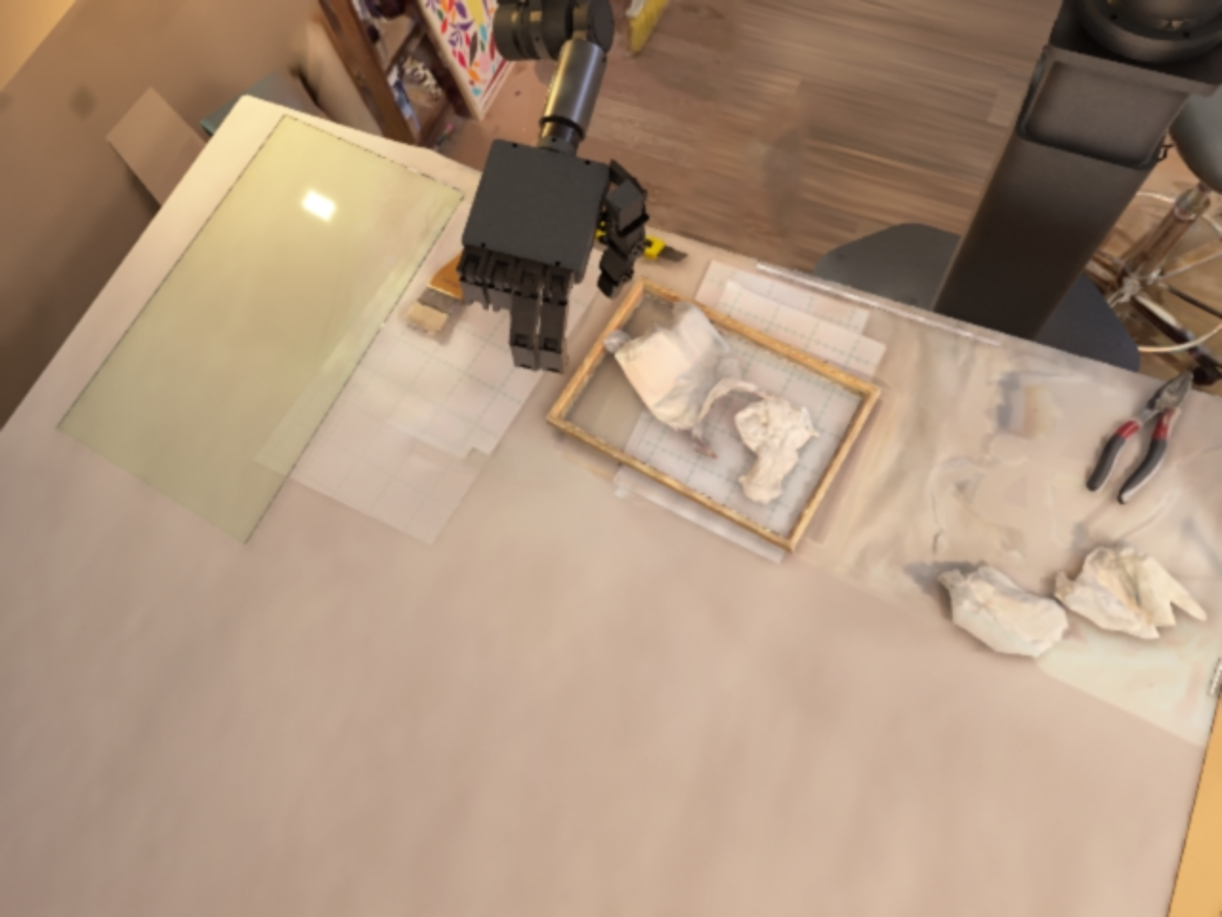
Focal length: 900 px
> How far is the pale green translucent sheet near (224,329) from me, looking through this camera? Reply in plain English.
The z-distance from the camera to the pale green translucent sheet near (224,329) is 1.130 m.
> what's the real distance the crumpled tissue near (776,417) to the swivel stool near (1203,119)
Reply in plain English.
A string stretched from the crumpled tissue near (776,417) to the swivel stool near (1203,119) would measure 0.866 m.
